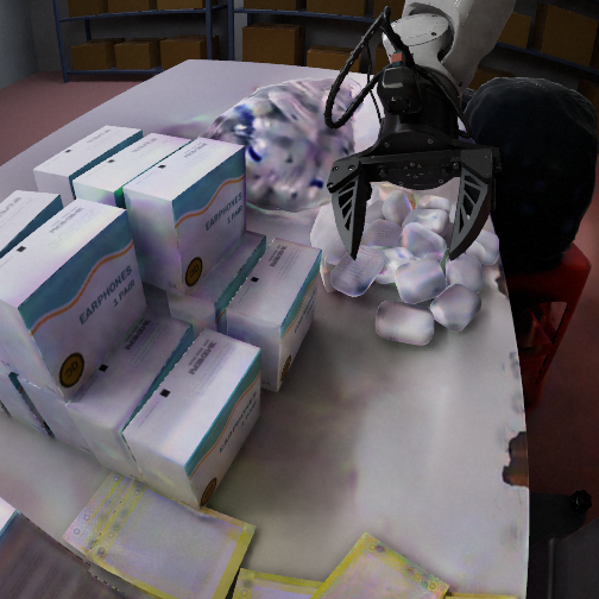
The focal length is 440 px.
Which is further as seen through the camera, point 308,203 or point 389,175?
point 308,203

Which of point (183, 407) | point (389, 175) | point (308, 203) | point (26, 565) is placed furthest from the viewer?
point (308, 203)

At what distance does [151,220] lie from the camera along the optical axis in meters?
0.291

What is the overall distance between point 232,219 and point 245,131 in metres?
0.286

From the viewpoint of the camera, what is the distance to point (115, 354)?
11.21 inches

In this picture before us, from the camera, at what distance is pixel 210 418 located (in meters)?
0.257

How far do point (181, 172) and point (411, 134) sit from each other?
0.187 meters

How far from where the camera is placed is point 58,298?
22.0 centimetres

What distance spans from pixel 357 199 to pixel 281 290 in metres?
0.098

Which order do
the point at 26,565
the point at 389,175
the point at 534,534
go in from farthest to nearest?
the point at 534,534
the point at 389,175
the point at 26,565

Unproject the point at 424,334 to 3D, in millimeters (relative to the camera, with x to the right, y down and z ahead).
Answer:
(123, 35, 416)

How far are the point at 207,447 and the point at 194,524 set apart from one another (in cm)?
7.7

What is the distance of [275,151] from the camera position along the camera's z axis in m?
0.562

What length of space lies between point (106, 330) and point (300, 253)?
181mm

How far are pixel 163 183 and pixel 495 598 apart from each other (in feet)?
1.272

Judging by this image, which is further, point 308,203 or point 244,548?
point 308,203

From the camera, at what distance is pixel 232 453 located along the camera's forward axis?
31.8 cm

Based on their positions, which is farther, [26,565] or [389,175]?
[389,175]

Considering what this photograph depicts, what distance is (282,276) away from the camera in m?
0.359

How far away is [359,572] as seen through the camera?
26.0 centimetres

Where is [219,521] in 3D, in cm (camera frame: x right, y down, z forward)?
(-5.4, 16.2, 28.6)

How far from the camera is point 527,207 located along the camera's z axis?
3.045 ft

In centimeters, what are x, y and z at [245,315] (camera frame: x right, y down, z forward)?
(-4.1, 1.2, 32.6)
